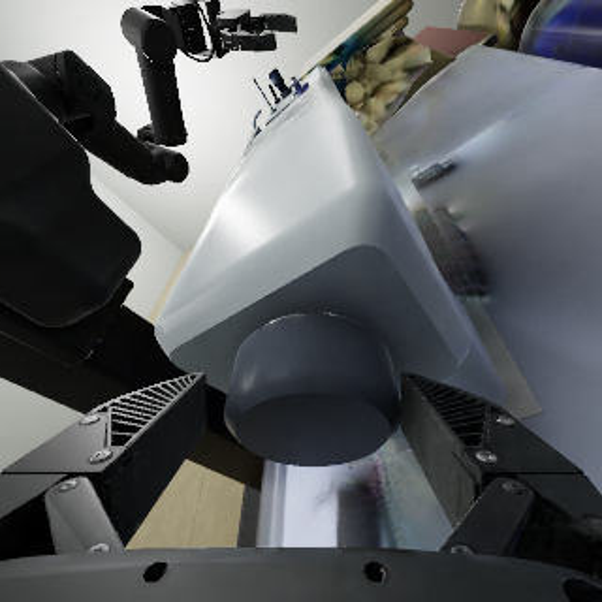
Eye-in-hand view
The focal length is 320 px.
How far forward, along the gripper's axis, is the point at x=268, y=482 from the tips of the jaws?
7.3 inches
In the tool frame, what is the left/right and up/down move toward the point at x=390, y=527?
right: 2.4 inches / down: 6.0 inches
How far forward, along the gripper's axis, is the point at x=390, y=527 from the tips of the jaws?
3.5 inches
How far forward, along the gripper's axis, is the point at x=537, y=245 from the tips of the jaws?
7.9 inches
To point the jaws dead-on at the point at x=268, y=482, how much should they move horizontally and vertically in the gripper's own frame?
left: 2.1 inches / down: 7.2 inches
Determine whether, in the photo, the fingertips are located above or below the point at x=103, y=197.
below
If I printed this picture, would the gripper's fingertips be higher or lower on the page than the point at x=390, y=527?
higher
